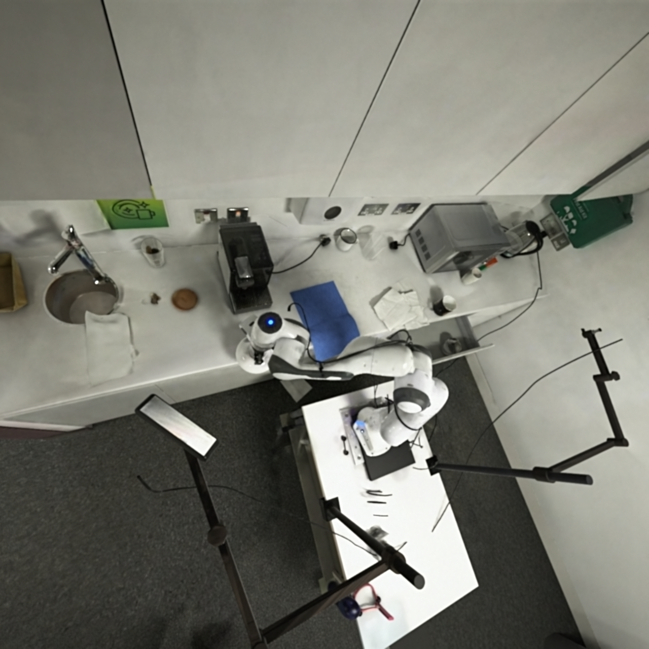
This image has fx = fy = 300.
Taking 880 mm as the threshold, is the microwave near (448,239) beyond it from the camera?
Yes

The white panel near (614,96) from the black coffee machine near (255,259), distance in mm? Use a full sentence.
A string stretched from the white panel near (614,96) to the black coffee machine near (255,259) would measure 1176 mm.

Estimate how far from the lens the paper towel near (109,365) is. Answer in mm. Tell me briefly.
The depth of the paper towel near (109,365) is 1122 mm.

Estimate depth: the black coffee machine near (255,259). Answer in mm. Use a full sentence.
The camera is separated from the black coffee machine near (255,259) by 1186 mm.

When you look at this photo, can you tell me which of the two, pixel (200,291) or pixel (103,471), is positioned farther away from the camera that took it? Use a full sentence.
Comparing pixel (200,291) with pixel (103,471), the object at greater depth is pixel (103,471).

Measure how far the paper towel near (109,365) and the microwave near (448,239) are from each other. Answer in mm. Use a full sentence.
The actual distance between the paper towel near (109,365) and the microwave near (448,239) is close to 1613 mm.

